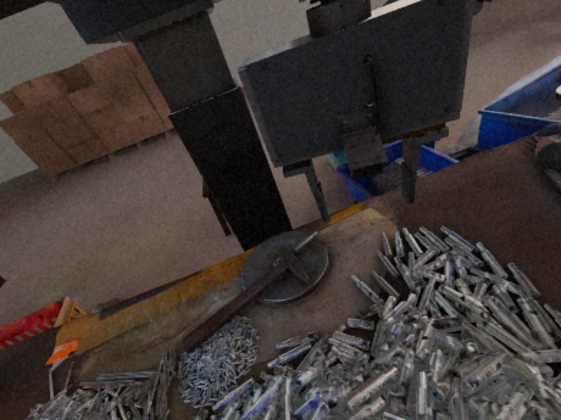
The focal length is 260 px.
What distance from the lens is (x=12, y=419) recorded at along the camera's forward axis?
315 mm

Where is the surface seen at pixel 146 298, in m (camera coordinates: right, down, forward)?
(-0.216, 0.144, 0.411)

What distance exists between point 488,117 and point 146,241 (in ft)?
5.686

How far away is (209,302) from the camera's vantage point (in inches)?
14.50

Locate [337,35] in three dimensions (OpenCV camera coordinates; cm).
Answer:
(3.6, -11.2, 17.2)

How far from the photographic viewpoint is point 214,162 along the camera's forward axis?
591 millimetres

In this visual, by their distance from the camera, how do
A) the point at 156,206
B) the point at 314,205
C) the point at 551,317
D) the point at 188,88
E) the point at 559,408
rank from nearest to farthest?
the point at 559,408, the point at 551,317, the point at 188,88, the point at 314,205, the point at 156,206

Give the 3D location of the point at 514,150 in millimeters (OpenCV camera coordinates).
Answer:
(381, -97, 431)

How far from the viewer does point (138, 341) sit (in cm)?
35.1

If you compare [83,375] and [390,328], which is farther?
[83,375]

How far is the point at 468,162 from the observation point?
1.443 feet

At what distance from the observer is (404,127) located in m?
0.207

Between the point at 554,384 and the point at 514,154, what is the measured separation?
36.5cm

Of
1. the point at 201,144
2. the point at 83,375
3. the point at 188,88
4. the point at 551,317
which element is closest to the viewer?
the point at 551,317

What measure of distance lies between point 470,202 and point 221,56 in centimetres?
49.0

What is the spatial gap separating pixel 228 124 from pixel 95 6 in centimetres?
26.5

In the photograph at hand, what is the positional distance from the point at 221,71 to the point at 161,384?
1.692 ft

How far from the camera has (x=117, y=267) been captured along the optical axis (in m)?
1.472

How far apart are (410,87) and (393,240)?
22.4 cm

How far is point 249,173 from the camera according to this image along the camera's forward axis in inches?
24.65

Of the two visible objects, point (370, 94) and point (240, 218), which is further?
point (240, 218)

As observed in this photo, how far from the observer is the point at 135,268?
141.2cm
